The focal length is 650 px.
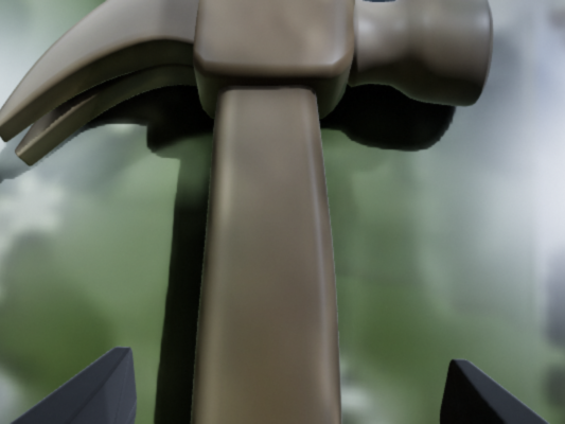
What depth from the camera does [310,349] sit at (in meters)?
0.14

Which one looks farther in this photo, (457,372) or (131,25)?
(131,25)

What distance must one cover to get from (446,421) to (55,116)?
0.12m

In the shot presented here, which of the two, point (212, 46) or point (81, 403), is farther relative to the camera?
point (212, 46)

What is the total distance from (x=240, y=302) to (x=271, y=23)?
2.62 inches

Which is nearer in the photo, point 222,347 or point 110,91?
point 222,347

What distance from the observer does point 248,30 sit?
15.5 centimetres

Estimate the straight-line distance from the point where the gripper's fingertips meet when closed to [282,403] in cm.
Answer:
2.0

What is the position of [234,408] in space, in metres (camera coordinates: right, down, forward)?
(-0.010, 0.040, 0.133)

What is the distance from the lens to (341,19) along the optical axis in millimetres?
157

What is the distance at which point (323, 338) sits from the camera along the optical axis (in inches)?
5.37

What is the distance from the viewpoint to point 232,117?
0.15 meters

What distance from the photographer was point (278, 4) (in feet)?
0.52

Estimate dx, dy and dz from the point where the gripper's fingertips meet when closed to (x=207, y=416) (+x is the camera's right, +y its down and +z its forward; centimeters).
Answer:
(-1.7, 1.2, 1.8)

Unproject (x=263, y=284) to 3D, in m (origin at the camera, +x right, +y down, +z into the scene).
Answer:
(-0.004, 0.016, 0.141)

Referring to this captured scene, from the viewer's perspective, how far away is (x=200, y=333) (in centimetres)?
14.0

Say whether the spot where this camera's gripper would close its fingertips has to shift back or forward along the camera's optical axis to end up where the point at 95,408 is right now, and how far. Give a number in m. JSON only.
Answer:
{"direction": "back", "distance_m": 0.024}

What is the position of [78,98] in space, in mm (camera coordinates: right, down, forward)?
(-52, -29, 167)

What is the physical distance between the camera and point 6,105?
153 millimetres

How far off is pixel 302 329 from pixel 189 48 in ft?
0.24

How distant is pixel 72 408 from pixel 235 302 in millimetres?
58

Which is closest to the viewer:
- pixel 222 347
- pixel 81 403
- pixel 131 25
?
pixel 81 403

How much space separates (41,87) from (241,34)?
0.05 metres

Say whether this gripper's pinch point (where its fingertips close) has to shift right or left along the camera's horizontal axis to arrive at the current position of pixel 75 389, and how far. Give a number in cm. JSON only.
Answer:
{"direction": "left", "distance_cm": 3.0}

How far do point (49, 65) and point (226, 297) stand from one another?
70 millimetres

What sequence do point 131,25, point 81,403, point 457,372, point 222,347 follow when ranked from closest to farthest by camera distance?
point 81,403 → point 457,372 → point 222,347 → point 131,25

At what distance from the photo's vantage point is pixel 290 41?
154 millimetres
